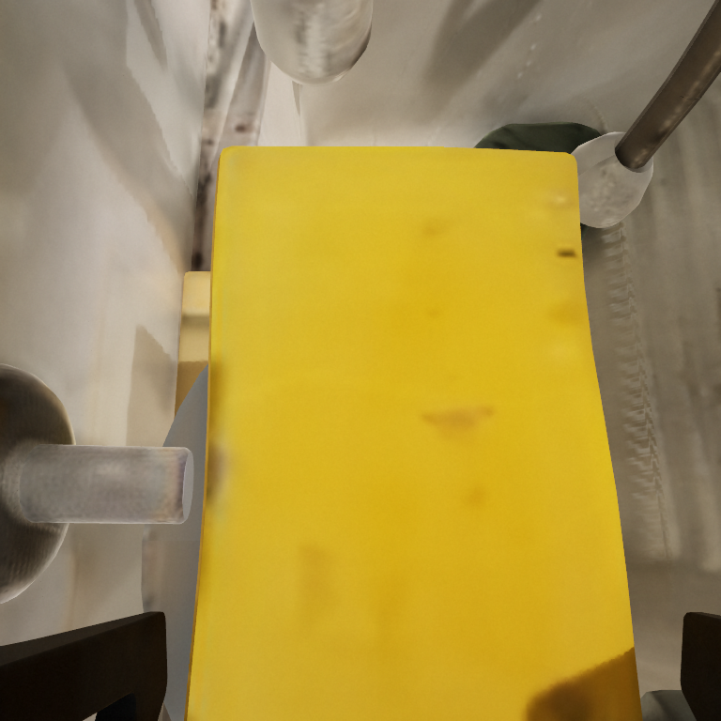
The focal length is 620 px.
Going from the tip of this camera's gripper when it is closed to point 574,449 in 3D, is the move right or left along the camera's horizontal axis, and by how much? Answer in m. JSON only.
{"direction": "right", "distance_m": 0.026}

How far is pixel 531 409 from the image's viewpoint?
0.358ft

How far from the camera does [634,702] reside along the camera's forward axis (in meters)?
0.096

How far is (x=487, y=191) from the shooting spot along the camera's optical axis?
0.122 m

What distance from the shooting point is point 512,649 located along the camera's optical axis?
0.097 m

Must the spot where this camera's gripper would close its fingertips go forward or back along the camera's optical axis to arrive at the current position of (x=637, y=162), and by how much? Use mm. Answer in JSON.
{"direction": "forward", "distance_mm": 75}

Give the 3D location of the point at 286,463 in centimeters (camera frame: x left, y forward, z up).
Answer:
(1.2, 10.4, -1.7)

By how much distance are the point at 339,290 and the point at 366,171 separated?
0.026m

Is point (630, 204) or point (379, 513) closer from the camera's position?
point (379, 513)

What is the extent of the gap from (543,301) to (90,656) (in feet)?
0.301

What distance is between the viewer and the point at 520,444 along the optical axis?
10.7 cm

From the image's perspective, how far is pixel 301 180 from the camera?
0.396 feet

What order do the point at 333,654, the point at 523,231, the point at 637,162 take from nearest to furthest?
1. the point at 333,654
2. the point at 523,231
3. the point at 637,162

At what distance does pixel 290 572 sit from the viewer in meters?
0.099

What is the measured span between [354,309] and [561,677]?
0.069 metres

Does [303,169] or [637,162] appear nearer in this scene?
[303,169]

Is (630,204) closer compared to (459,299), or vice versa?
(459,299)

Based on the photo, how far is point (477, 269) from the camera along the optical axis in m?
0.117

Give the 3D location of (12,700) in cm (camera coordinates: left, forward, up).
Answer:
(3.5, 6.3, -3.4)

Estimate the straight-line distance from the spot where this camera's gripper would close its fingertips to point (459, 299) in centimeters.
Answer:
6.2

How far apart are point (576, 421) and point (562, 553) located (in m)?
0.023

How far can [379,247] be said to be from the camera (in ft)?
0.385

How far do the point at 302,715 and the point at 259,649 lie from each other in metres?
0.011

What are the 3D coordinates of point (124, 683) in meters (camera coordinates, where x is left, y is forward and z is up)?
(0.034, 0.088, -0.046)

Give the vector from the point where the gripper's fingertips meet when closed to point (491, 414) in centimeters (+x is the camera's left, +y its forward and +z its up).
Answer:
(-1.2, 0.1, 4.1)

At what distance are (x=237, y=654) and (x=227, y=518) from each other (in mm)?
21

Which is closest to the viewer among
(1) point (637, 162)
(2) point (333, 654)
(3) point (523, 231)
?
(2) point (333, 654)
